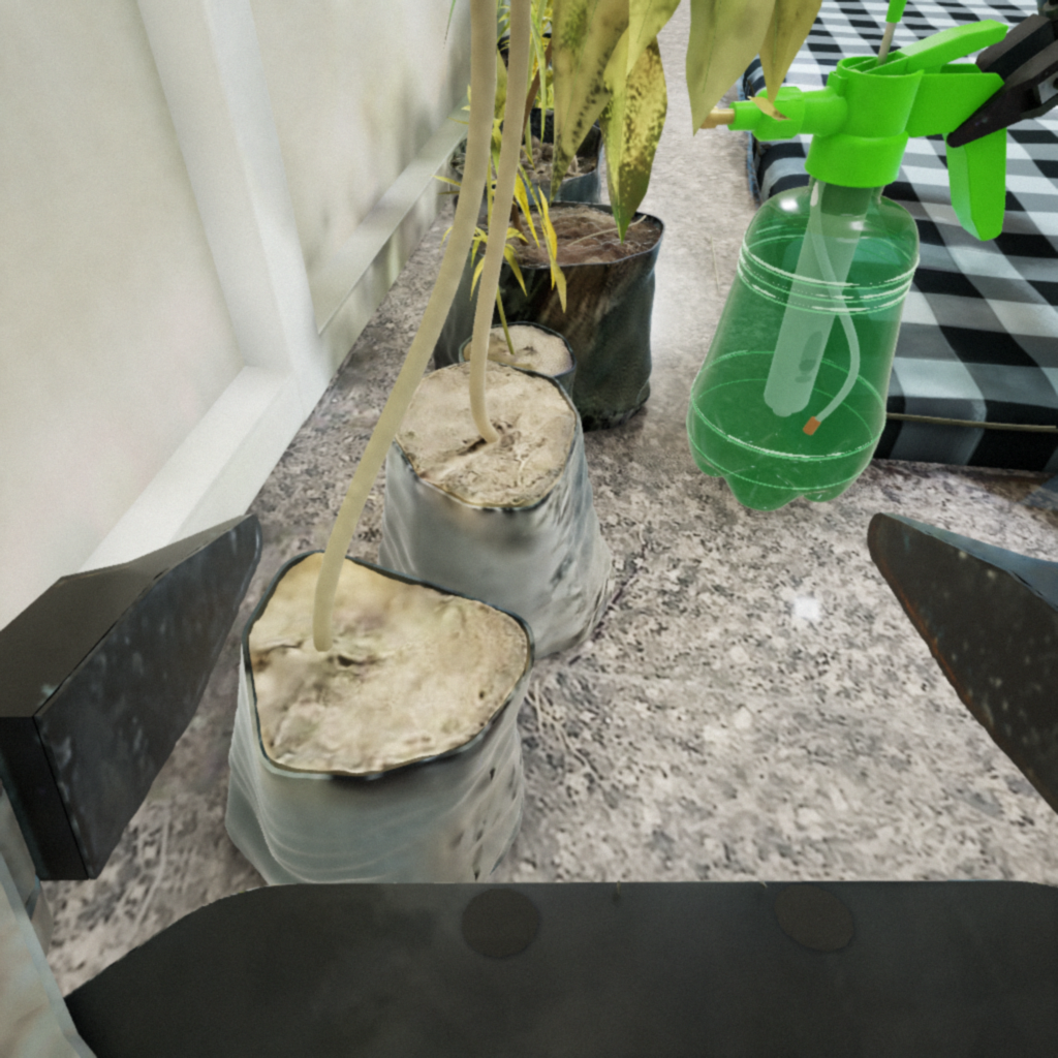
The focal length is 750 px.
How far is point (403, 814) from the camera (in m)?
0.24
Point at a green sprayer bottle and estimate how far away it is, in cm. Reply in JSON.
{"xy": [828, 296], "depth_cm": 36.3}
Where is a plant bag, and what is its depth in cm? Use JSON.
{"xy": [363, 759], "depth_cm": 22.4}
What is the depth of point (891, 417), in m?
0.49
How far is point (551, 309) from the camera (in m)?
0.49
